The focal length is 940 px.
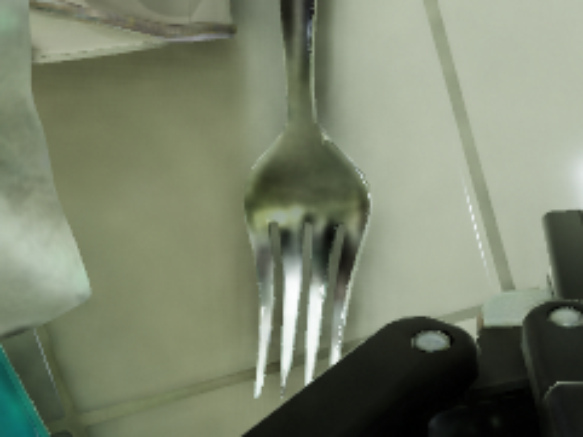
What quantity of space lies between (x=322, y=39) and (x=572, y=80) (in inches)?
2.25

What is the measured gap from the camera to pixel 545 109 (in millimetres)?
209

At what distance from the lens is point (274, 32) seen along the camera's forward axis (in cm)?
21.8

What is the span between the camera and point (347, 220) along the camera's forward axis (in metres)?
0.218

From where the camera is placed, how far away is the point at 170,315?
232mm

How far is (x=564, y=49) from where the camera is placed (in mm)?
207

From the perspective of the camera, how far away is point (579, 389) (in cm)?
9.9

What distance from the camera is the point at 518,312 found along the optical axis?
0.136 m

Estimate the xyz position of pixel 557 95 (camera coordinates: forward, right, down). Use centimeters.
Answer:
(20.9, 6.0, -2.8)

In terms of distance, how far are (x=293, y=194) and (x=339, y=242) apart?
1.6 centimetres

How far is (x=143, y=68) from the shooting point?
22.4cm

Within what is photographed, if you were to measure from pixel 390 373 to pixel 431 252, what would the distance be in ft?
0.351

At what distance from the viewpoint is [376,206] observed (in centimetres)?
21.9

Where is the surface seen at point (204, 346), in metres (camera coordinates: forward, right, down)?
(0.231, -0.020, 0.031)

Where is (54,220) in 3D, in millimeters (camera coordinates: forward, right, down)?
(122, -29, 0)

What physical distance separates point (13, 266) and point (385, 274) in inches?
4.73
